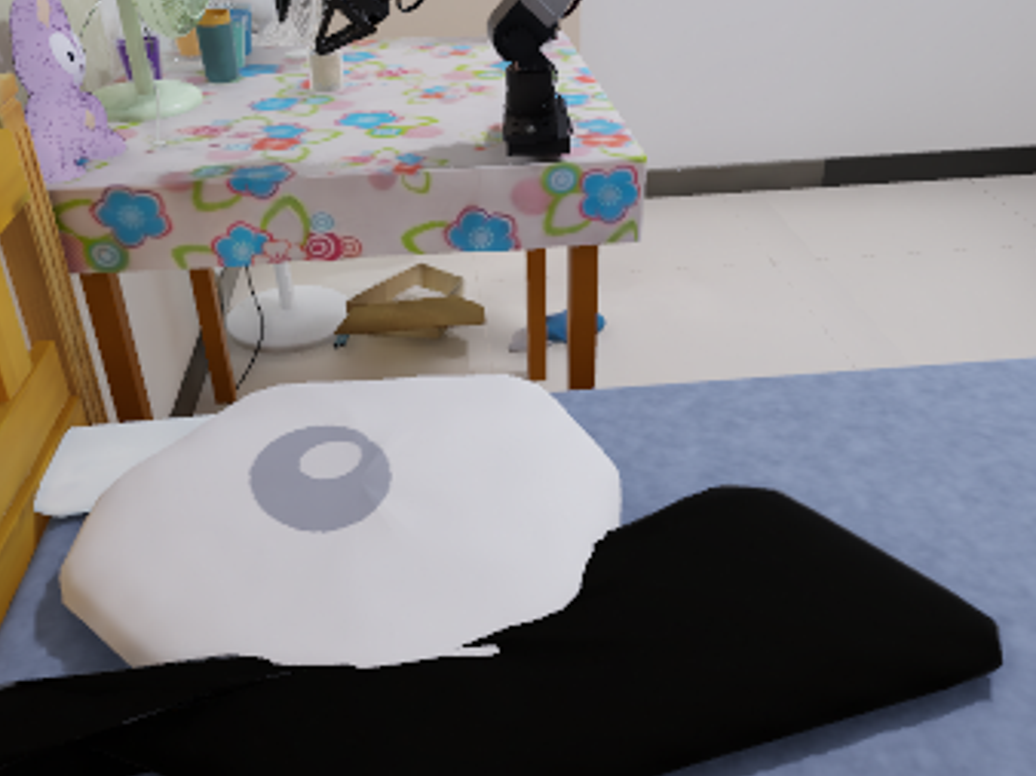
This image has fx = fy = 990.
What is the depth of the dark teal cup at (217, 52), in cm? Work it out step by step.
Physical size ≈ 11.6 cm
Opposite edges: (211, 9), (222, 82)
Size in pixels = sqrt((222 - 211)^2 + (82 - 9)^2) = 74 px
Distance from the camera = focal length * physical size / size in pixels = 990 * 11.6 / 74 = 155.2 cm
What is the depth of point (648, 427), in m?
1.268
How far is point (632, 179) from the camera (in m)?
1.292
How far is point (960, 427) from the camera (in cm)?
124.3
